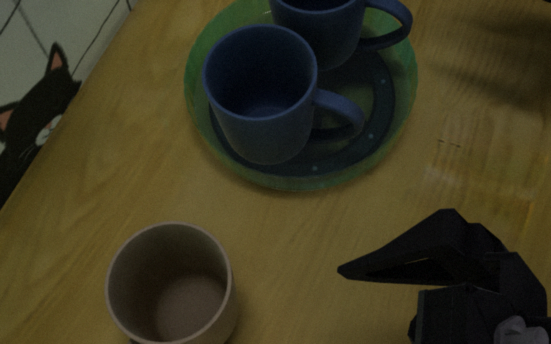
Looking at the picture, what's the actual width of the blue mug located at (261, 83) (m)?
Around 0.085 meters across.
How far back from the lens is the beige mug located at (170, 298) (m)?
The beige mug located at (170, 298) sits about 0.540 meters away.
